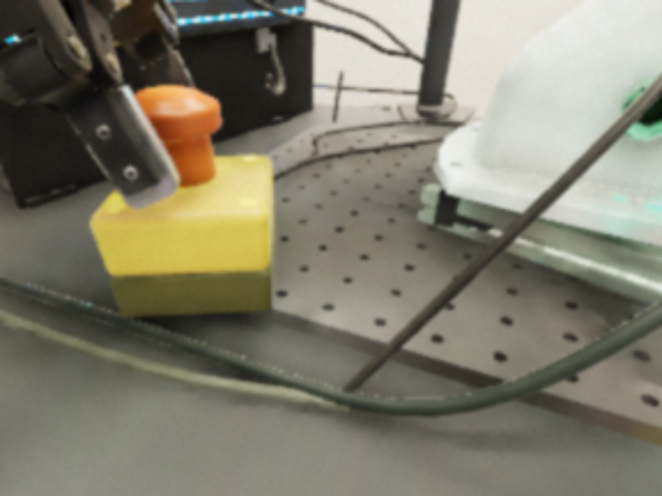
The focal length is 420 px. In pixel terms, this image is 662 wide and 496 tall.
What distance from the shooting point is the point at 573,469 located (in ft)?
0.470

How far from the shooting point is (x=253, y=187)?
0.626 ft

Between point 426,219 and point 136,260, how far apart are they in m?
0.180

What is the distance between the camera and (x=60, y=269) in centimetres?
23.7

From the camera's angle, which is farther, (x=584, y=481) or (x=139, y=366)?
(x=139, y=366)

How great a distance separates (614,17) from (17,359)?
0.302 m

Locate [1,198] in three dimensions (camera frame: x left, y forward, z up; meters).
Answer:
(0.272, 0.325, 0.036)

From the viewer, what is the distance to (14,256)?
249 mm

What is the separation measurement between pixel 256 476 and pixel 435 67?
0.474 meters

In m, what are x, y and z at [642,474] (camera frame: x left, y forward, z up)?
(-0.101, 0.144, -0.077)

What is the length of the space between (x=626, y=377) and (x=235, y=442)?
0.151m

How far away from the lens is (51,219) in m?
0.295

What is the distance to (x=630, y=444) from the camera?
15.4 cm

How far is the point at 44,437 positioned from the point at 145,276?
7.4 centimetres

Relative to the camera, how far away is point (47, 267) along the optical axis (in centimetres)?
23.9

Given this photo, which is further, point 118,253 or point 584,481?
point 118,253

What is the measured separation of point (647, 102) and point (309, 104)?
1.523 feet

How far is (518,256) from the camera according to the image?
0.250 meters

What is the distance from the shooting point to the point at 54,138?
0.315 m

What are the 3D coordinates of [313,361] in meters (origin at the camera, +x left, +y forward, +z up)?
(0.010, 0.181, -0.052)
